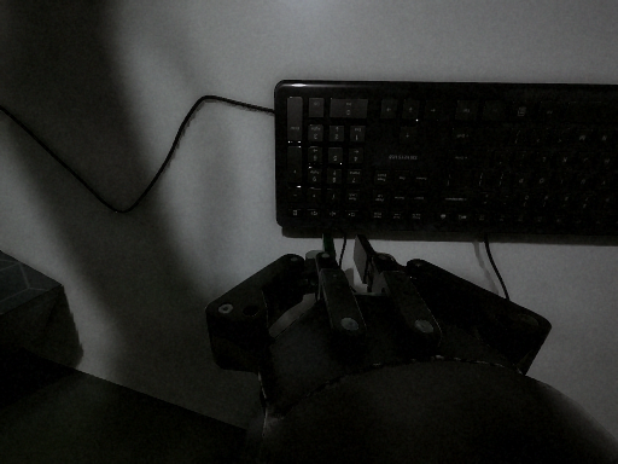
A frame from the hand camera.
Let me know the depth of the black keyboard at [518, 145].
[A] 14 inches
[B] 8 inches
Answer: B
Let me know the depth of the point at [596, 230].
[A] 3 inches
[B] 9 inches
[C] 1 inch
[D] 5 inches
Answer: B
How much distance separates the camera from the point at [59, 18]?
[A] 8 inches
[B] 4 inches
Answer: A
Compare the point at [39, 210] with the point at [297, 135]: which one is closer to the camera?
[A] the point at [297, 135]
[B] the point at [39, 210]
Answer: A
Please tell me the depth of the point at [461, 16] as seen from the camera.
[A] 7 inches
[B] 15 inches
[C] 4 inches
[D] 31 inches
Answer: A
